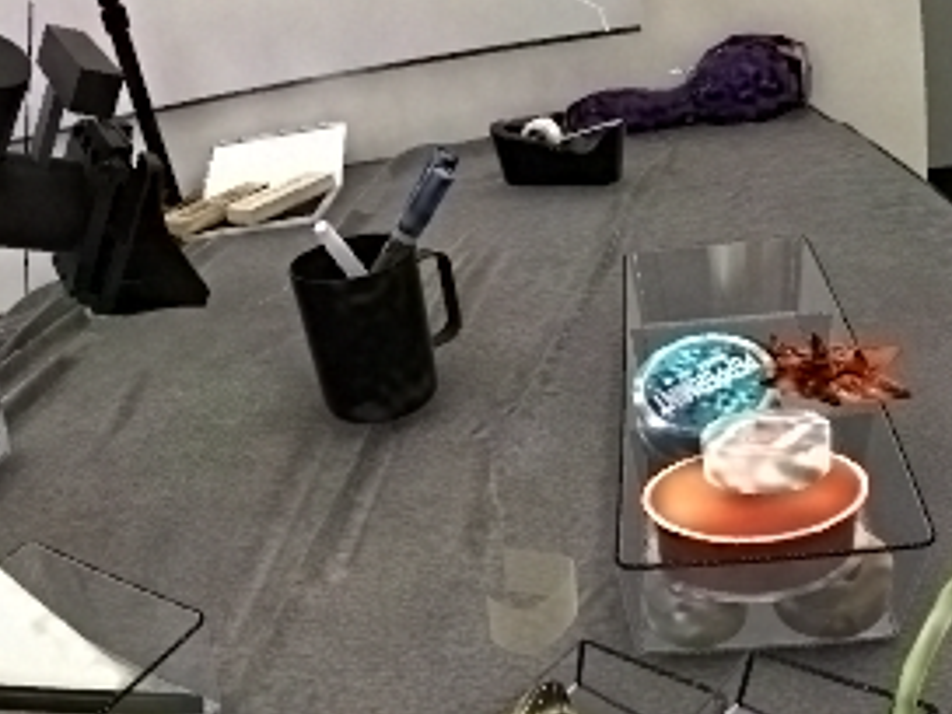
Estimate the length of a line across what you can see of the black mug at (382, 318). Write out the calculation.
Physical span ~ 12.7 cm
Edge pixels: (360, 234), (409, 415)
Apparent span = sqrt((409 - 360)**2 + (415 - 234)**2) = 188 px
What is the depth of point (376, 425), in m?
0.582
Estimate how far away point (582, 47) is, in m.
1.163
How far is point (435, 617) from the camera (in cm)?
40.8
